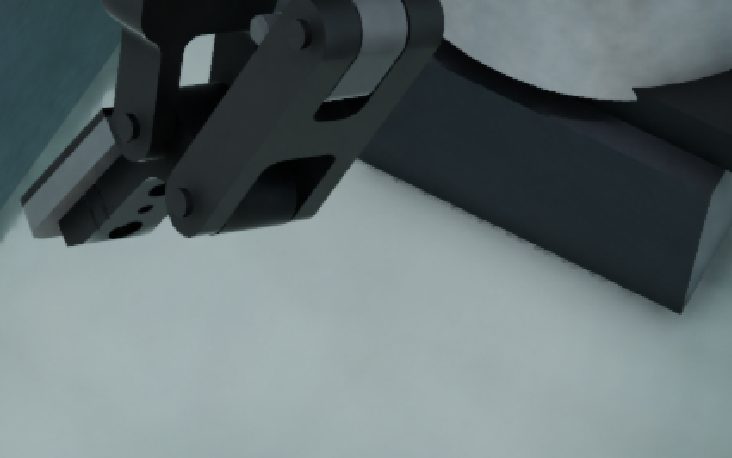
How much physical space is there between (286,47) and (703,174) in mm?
618

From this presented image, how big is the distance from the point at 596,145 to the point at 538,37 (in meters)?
0.041

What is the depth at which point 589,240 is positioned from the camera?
56.67 inches

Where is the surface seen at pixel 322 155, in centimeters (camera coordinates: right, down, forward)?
(-0.7, -1.2, 81.3)

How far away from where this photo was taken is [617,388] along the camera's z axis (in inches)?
56.51

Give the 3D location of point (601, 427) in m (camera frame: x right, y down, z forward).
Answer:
(0.069, 0.059, 1.428)

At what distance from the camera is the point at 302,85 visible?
2.565 ft

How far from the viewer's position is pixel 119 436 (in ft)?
4.642

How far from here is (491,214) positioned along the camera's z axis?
1.455 metres

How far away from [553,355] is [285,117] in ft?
2.155

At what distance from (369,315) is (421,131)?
0.187 ft

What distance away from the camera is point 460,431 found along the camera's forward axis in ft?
4.672

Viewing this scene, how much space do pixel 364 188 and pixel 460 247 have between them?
35 mm

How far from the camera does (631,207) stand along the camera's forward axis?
1.414 meters

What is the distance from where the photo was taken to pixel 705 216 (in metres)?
1.399

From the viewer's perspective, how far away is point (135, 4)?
0.809 m

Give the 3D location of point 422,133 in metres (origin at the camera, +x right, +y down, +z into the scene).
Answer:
(0.017, -0.028, 1.438)

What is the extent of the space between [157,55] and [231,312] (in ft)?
2.057
